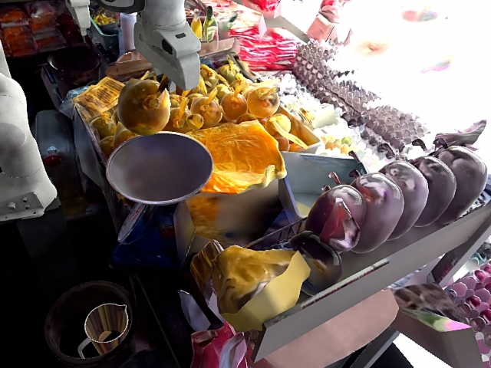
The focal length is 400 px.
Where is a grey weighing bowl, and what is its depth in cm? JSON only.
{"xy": [137, 160], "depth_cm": 108.3}
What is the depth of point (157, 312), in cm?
109.7
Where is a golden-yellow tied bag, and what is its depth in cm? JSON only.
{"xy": [143, 101], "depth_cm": 90.7}
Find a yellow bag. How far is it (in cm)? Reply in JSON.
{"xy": [258, 293], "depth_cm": 68.8}
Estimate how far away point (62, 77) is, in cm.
172.8
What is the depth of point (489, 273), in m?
1.286
